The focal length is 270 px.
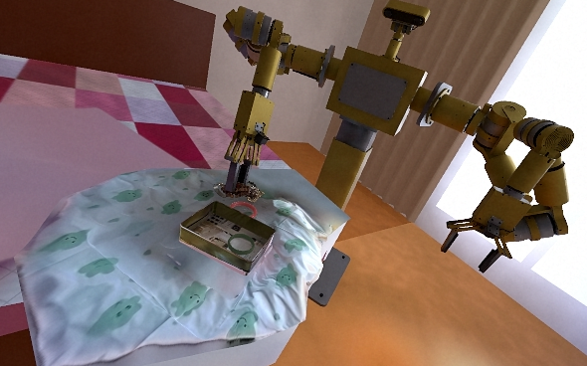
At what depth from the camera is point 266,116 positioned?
66.3cm

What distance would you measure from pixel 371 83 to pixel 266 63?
21.81 inches

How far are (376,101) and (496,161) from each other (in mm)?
449

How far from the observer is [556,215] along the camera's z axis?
68.8cm

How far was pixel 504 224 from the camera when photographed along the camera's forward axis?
2.175ft

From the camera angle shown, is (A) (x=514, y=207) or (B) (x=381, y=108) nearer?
(A) (x=514, y=207)

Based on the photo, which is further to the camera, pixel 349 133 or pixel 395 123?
pixel 349 133

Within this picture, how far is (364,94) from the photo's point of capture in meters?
1.048

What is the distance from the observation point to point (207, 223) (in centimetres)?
74.8

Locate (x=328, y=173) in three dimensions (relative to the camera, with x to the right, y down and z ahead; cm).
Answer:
(16.0, -4.3, 122.6)

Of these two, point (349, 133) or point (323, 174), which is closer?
point (349, 133)

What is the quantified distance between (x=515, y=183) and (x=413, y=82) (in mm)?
502

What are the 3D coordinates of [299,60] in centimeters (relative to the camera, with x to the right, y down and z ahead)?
(2.6, -51.3, 111.9)

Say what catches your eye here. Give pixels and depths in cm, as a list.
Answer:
- open tin box (223, 258): 64.0 cm

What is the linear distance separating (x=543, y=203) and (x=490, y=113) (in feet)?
1.050

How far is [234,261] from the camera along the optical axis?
2.069ft

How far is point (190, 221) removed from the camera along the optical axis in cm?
69.4

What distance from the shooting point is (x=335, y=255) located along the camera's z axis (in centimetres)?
163.3
